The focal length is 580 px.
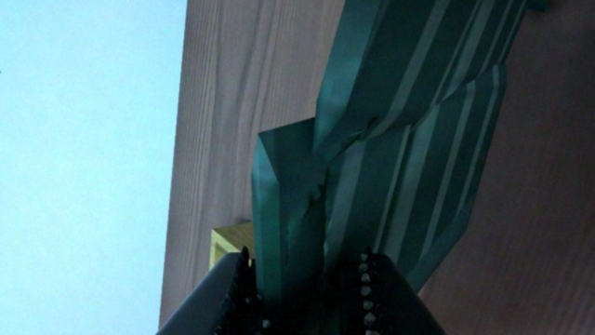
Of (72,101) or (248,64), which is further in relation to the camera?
(72,101)

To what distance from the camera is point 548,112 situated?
0.27 meters

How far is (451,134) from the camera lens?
0.13 meters

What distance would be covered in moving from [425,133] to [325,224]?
0.04 m

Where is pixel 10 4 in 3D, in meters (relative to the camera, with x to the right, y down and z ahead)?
(-0.235, -0.134, 0.478)

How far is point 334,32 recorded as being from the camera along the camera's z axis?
386 mm

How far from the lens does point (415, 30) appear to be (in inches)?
3.10

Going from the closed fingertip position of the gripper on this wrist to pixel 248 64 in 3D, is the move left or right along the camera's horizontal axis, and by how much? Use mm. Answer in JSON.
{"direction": "left", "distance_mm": 42}

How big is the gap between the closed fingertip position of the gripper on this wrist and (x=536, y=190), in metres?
0.21

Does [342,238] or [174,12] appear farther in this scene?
[174,12]

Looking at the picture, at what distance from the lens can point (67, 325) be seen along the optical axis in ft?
2.06

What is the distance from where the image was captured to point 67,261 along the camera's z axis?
0.60m

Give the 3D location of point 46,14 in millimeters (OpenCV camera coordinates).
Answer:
(-214, -130, 496)

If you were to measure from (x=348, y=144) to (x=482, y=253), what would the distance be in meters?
0.25

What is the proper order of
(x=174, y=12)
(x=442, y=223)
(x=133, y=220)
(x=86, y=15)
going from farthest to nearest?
(x=133, y=220) → (x=174, y=12) → (x=86, y=15) → (x=442, y=223)

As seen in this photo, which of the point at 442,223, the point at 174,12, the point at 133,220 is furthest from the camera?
the point at 133,220

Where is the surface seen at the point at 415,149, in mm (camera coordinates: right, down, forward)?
(23, -4, 116)

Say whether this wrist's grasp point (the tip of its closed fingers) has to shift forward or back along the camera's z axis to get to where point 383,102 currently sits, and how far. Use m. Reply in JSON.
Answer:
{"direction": "back", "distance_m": 0.018}

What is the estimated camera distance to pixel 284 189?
0.221 ft

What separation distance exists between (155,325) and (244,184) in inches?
11.41

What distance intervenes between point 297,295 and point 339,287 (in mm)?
19

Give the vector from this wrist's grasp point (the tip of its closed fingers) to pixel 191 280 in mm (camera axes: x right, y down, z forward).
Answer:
(-112, 99, 510)

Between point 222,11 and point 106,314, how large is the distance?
1.195ft

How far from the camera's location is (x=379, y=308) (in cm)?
7.3

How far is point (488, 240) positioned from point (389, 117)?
0.23 m

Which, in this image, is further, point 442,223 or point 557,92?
point 557,92

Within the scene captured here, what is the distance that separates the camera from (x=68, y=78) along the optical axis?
52.8cm
